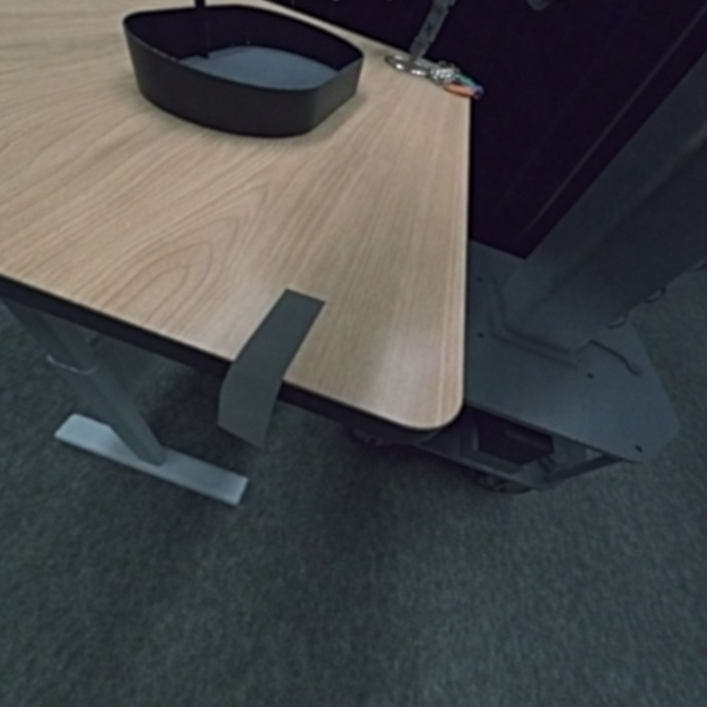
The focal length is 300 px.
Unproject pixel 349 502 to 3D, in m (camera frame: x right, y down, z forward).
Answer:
(-0.019, 0.389, 0.707)

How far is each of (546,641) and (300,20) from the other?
3.909ft

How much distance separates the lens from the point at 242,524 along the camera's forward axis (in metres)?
0.598

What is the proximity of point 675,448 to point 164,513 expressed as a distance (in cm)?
171.1

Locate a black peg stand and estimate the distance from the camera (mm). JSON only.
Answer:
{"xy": [229, 81], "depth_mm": 215}

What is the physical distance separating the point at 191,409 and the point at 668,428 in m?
0.996

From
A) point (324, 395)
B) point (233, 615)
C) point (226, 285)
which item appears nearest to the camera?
point (324, 395)

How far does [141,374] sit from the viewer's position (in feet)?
1.530

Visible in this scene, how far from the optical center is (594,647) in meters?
0.673

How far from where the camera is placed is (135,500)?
0.559 metres

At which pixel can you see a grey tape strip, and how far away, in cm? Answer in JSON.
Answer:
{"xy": [237, 405], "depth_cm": 10.2}

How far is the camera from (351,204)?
220 mm

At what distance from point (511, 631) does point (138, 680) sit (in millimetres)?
765

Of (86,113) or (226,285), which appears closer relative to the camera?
(226,285)

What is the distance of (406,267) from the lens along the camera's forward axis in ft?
0.618

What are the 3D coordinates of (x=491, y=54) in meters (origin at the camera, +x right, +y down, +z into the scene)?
(0.450, -1.007, 1.262)

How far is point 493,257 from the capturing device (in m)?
0.820

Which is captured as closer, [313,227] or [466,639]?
[313,227]

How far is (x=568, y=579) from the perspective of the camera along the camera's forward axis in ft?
2.493
